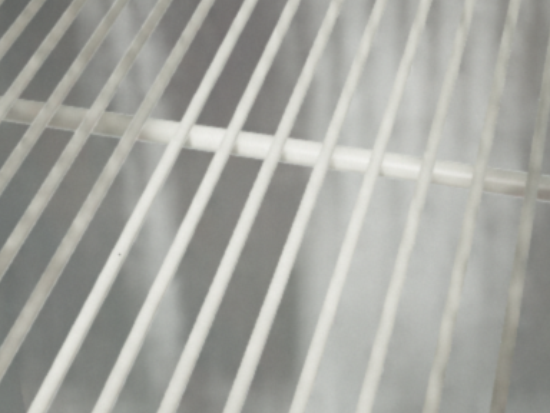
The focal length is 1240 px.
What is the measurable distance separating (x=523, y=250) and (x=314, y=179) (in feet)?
0.137

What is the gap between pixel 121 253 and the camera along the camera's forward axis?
22.3 cm

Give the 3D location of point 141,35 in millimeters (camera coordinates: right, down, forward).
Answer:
(-30, -39, 281)

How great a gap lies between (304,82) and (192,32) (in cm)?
3.3

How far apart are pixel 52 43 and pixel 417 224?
10.0 cm

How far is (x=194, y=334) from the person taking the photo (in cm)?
20.7

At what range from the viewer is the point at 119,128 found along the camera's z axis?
0.260 m

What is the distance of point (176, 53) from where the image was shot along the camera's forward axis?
275 millimetres

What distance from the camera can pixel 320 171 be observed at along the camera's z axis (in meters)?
0.242

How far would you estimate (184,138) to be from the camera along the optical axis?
0.251 metres

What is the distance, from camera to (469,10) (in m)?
0.289

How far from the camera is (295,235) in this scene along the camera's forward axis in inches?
8.91

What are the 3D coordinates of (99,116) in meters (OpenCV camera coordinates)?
(-0.037, -0.019, 0.259)

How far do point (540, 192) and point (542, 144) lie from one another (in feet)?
0.036

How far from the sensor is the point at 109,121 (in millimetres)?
260

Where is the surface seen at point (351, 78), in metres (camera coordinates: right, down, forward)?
(0.016, -0.027, 0.267)
